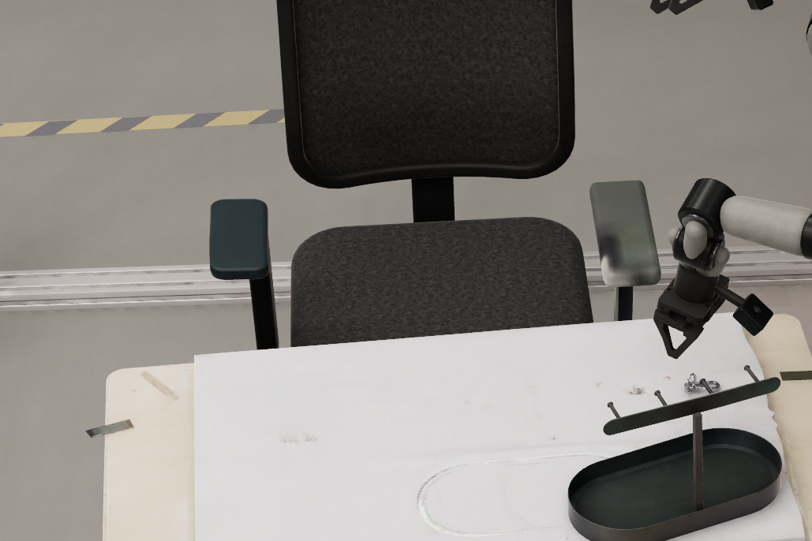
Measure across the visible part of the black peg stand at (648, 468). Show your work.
Actual size ≈ 27.8 cm
Endpoints: (568, 490), (763, 437)
Size in pixels = √((763 - 568)² + (490 - 437)²) = 202 px
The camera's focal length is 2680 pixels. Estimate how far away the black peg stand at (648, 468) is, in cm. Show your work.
Depth = focal length · actual size / size in pixels = 2680 · 27.8 / 202 = 368.8 cm
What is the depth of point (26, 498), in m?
4.565
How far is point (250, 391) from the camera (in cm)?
375.4
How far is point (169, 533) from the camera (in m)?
3.543
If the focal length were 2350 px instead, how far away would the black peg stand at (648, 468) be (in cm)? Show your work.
Depth = focal length · actual size / size in pixels = 2350 · 27.8 / 202 = 323.4 cm
